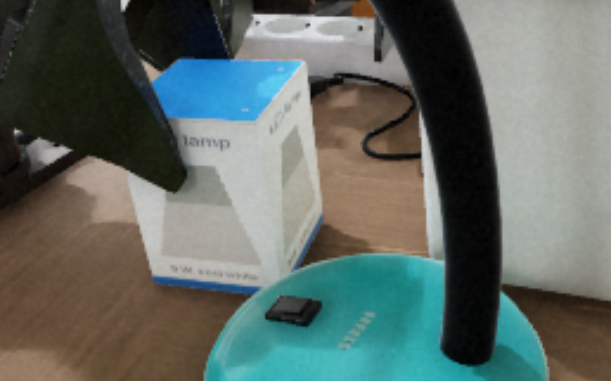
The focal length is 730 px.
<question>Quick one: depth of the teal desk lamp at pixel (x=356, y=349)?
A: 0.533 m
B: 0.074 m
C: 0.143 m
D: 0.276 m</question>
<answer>D</answer>
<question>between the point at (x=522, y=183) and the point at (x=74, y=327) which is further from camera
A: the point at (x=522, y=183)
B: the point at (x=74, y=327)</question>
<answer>B</answer>
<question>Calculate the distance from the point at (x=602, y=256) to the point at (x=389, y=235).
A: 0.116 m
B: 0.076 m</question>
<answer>A</answer>
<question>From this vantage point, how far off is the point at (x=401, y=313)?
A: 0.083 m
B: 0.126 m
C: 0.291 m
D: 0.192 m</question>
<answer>C</answer>
